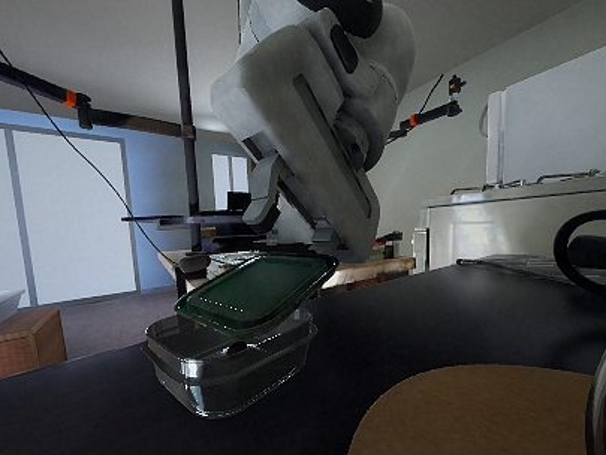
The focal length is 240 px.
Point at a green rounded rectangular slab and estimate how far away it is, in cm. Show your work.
Pixel: (261, 277)
Edge pixels: (203, 326), (330, 254)
Apparent size = sqrt((330 - 203)^2 + (326 - 254)^2) = 146 px
True size ≈ 9.6 cm
Distance from the camera = focal length * true size / apparent size = 240 * 9.6 / 146 = 15.8 cm
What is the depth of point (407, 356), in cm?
15.8
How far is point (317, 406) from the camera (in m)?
0.118
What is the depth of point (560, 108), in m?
1.091
